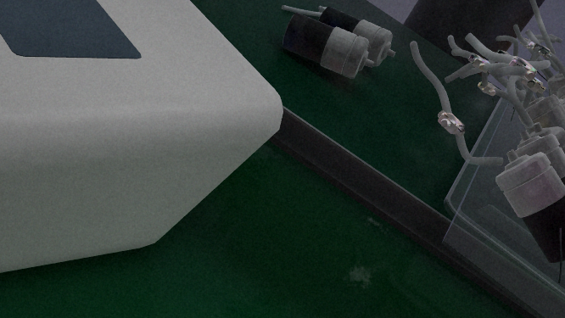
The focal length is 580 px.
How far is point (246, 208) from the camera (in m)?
0.23
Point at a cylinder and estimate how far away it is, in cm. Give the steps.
Position in the image: (346, 45)
Edges: (286, 29), (373, 64)
Apparent size = sqrt((373 - 286)^2 + (64 - 29)^2) = 94 px
Physical size ≈ 6.0 cm
Distance = focal length * physical size / apparent size = 580 * 6.0 / 94 = 37.0 cm
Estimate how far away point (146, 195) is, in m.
0.16
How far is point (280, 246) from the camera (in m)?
0.22
